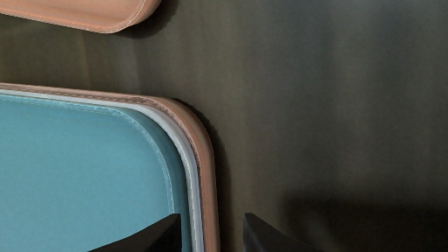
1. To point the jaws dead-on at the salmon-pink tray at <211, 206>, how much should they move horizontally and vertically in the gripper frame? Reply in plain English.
It's 0.2cm left and 2.1cm down in the gripper's frame.
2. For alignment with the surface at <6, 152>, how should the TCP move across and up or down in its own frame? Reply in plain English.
To line the gripper up with the surface at <6, 152> in its own frame, it should move 12.4cm left and 1.9cm down.
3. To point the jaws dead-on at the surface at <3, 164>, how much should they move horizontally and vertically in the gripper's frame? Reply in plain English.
The sideways and vertical offset from the gripper's axis to the surface at <3, 164> is 12.9cm left and 2.8cm down.
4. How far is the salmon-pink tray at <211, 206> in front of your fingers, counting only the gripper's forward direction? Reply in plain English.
I'd say 5.4cm.
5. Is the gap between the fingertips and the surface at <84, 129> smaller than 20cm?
Yes.
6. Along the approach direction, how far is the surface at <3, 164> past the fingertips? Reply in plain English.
11.7cm forward.
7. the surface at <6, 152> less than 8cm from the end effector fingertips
No.
